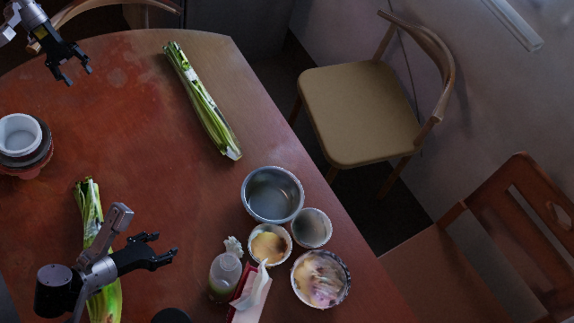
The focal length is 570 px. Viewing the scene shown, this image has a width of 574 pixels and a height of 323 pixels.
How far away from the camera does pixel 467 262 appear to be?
1.94 meters

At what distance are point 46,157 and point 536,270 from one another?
4.685 ft

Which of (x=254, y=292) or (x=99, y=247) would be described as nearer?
(x=99, y=247)

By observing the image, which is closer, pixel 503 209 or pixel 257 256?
pixel 257 256

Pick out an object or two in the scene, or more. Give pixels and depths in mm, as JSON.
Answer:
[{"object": "red tissue pack", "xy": [250, 309], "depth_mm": 1323}, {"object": "steel bowl", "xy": [277, 200], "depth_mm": 1565}, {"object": "plastic bowl", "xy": [19, 134], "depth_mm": 1461}, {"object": "patterned bowl", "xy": [329, 280], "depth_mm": 1438}, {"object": "chair", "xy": [340, 106], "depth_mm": 2157}]

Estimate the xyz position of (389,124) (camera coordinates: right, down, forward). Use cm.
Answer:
(39.0, -14.1, 216.1)

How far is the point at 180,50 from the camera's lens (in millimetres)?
1699

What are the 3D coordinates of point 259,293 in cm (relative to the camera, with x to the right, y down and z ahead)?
(-6.1, 29.5, 126.9)

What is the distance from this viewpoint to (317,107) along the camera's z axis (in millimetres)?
2134

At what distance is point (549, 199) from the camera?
161.3 centimetres

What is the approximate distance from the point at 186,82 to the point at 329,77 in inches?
28.22

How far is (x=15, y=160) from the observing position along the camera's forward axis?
1.45 m

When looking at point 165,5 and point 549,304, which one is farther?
point 165,5

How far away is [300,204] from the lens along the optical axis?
58.97 inches

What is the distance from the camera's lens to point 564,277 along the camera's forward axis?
64.37 inches

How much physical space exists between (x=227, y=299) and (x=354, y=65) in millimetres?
1219

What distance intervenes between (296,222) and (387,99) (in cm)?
89.0

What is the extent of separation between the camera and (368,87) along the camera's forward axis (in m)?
2.23
